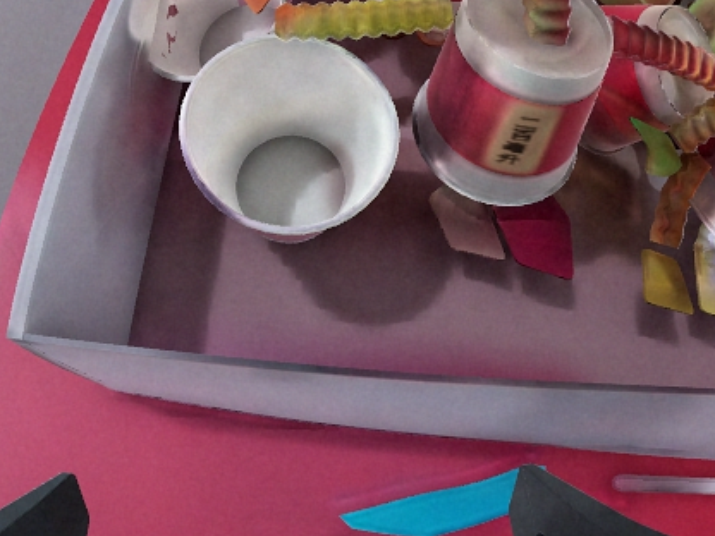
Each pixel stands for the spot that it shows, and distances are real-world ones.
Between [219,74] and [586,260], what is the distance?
0.20 metres

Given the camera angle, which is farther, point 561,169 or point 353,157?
point 353,157

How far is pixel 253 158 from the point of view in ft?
0.84

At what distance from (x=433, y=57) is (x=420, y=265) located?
12.9 cm

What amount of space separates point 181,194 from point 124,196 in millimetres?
45

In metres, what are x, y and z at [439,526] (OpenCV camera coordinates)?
(0.038, 0.113, 0.227)

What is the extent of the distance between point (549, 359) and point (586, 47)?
146 mm

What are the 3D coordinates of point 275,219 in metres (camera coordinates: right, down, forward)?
(-0.037, -0.023, 0.254)

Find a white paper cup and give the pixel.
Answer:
(243, 117)

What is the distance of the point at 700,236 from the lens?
0.25 meters

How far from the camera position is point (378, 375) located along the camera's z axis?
163 mm

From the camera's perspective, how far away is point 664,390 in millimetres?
174

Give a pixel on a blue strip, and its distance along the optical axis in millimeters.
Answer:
[463, 507], 231 millimeters

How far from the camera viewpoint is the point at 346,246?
0.26 m

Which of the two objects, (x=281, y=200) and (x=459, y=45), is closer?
(x=459, y=45)

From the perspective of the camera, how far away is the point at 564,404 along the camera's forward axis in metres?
0.19

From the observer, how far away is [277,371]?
16.3 cm

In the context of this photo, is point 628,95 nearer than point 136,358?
No

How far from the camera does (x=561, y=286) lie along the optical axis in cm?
27.0
